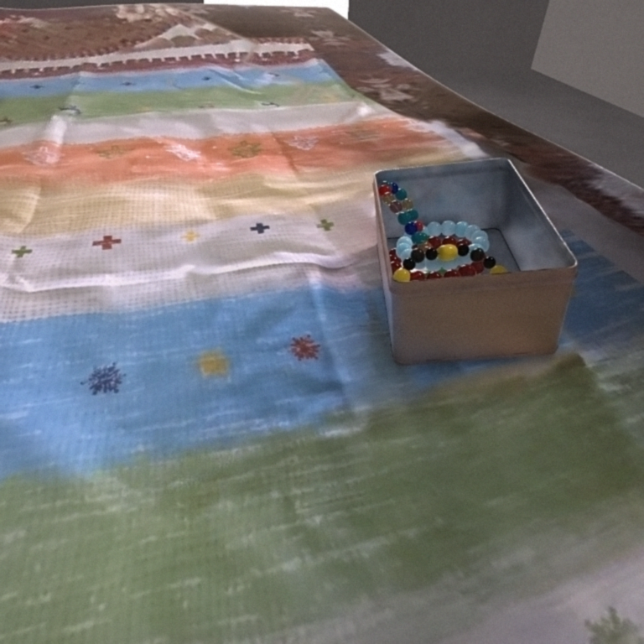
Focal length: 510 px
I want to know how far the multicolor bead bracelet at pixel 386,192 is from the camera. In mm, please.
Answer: 368 mm.
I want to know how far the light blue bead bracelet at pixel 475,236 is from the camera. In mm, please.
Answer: 381 mm.
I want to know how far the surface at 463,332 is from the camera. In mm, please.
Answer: 306 mm.
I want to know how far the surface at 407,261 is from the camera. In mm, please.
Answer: 342 mm.
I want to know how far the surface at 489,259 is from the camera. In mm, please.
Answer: 348 mm.
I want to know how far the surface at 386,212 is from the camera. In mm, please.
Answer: 418 mm.
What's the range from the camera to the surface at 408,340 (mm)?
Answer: 311 mm.
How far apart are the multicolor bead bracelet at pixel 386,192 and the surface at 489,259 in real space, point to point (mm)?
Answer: 88 mm.
